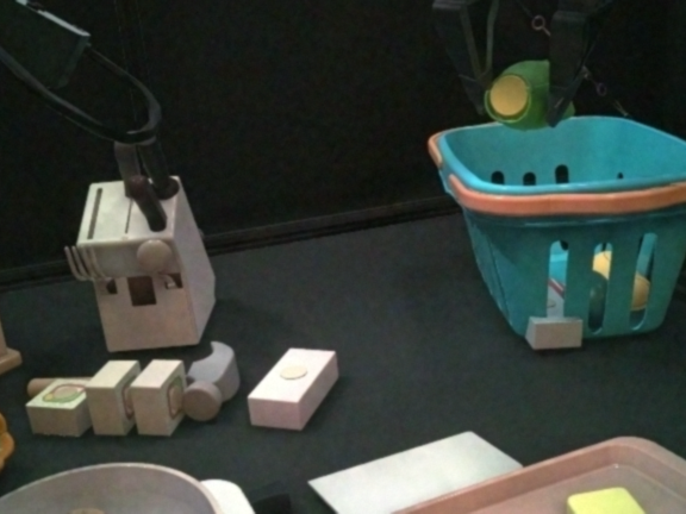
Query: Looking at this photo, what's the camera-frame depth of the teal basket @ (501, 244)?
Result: 54.8 cm.
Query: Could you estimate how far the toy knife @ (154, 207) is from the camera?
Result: 55.6 cm.
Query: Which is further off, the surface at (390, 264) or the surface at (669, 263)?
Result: The surface at (390, 264).
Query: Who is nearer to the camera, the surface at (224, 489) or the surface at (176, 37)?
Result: The surface at (224, 489).
